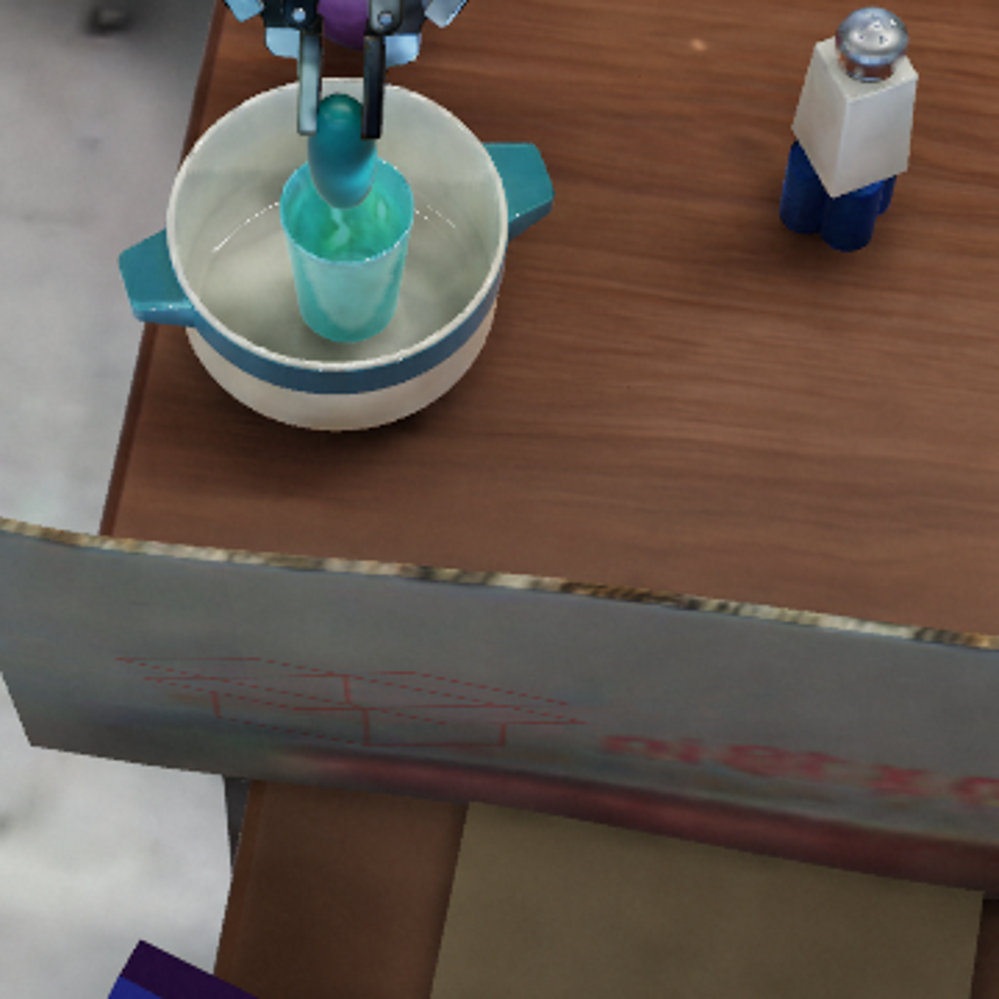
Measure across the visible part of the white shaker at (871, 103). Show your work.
Physical size ≈ 4.1 cm
Edges: (802, 96), (912, 108)
Size in the image = √((912 - 802)² + (108 - 96)²) = 111 px
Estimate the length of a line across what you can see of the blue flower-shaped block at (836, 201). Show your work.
Physical size ≈ 3.7 cm
Edges: (783, 182), (876, 216)
Size in the image = √((876 - 783)² + (216 - 182)²) = 99 px
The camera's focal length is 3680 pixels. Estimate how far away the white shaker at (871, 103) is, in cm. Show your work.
Distance = focal length × physical size / size in the image = 3680 × 4.1 / 111 = 135.9 cm
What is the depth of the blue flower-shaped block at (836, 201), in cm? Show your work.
Distance = focal length × physical size / size in the image = 3680 × 3.7 / 99 = 137.5 cm
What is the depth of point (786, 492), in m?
1.34
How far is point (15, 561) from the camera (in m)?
1.21
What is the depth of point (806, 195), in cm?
137.2
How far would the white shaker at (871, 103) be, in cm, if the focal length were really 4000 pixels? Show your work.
Distance = focal length × physical size / size in the image = 4000 × 4.1 / 111 = 147.7 cm
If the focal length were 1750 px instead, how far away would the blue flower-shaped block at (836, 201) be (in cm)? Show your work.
Distance = focal length × physical size / size in the image = 1750 × 3.7 / 99 = 65.4 cm
